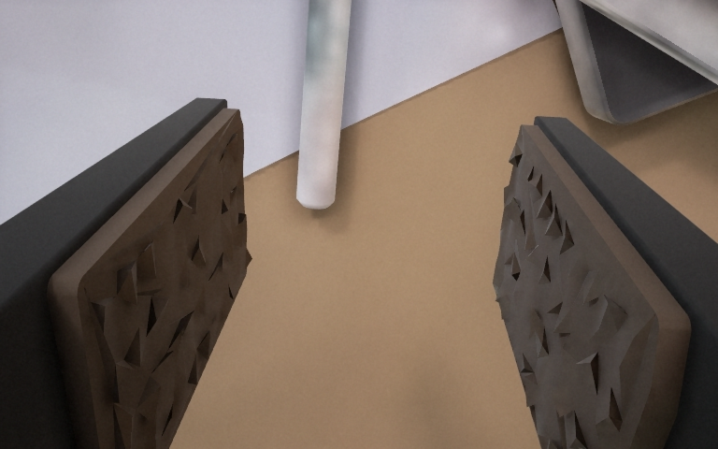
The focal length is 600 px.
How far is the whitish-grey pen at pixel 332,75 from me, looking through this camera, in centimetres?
14.5 cm
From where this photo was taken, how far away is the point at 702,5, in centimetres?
12.5 cm
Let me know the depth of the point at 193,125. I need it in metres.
0.067 m
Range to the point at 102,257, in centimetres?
4.1 cm
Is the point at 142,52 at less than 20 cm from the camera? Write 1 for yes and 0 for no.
1
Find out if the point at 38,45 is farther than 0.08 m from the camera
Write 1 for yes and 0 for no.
1
